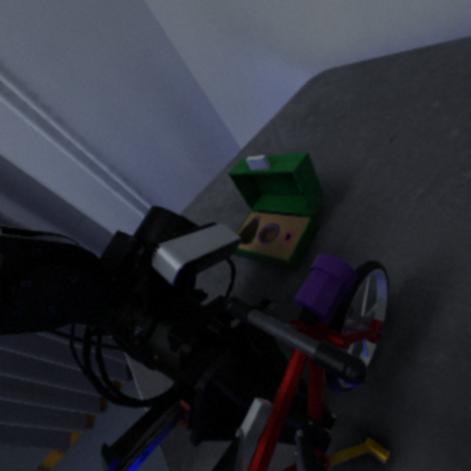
how long is the thing, the lamp
Give it in cm. No need to be exact. 3 centimetres.
How far should the jaws open to grab the lamp? Give it in cm. No need to be exact. 2 centimetres.
Give me the depth of the case. Give it in cm. No need to be exact. 39 centimetres.
How far away from the viewer does the lamp sit? Give it in cm. No need to be exact. 13 centimetres.
